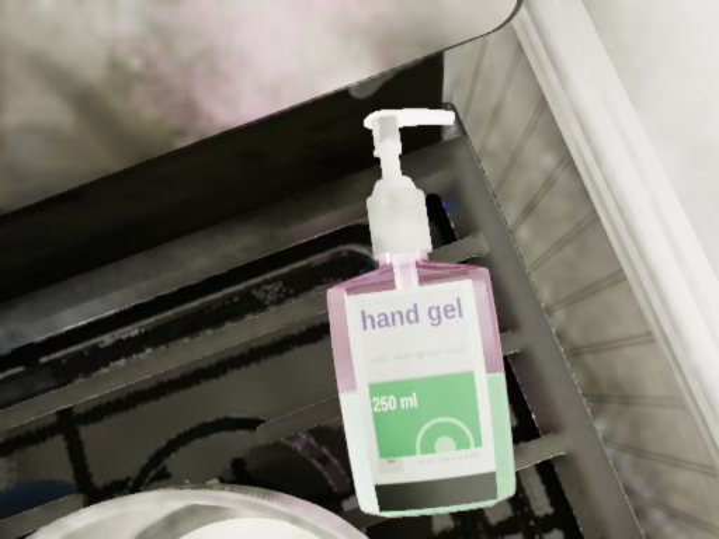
Report the depth value at the surface at (510, 209). (in millimeters) Leave out the unit.
571
Distance from the surface at (707, 378) to the hand sanitizer bottle at (409, 361) (millimeters)? Leave out the unit.
162
Checking: how far is the surface at (555, 16) from the surface at (247, 174) (millimeters)? Leave out the unit.
194
So which is further, the hand sanitizer bottle at (409, 361) or the surface at (228, 367)?
surface at (228, 367)
the surface at (100, 18) vs the surface at (83, 117), which is further away
surface at (83, 117)
Less than 500 millimeters between the lens and the surface at (247, 174)?
Yes
how far the surface at (100, 18) from the surface at (510, 209)
(in millimeters) Leave out the unit.
455
Please tell me the depth of the surface at (555, 16) as seen from the camera. (in millimeters) Leave out the unit.
340
